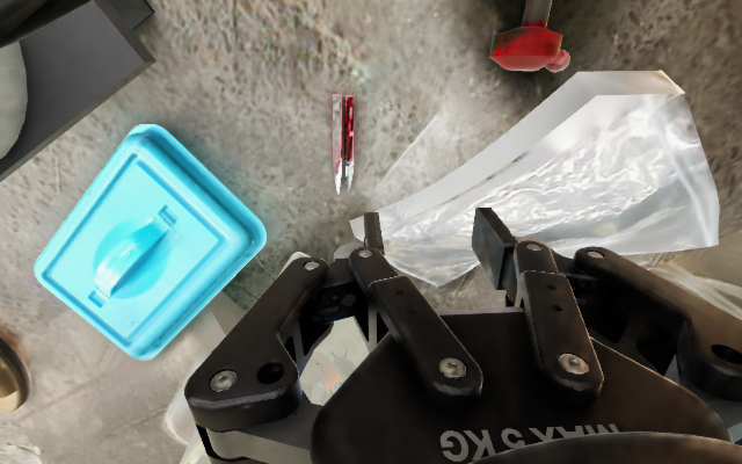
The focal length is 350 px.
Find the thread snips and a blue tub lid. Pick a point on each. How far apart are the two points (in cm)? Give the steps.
Thread snips: at (336, 157), depth ≈ 36.7 cm
Blue tub lid: at (179, 212), depth ≈ 37.0 cm
Difference across the image ≈ 17.5 cm
Depth difference = 37.0 - 36.7 = 0.3 cm
Straight-line distance = √(difference across the image² + depth difference²) = √(17.5² + 0.3²) = 17.5 cm
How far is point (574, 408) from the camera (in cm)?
7.2
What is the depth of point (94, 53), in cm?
16.6
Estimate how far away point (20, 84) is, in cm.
16.8
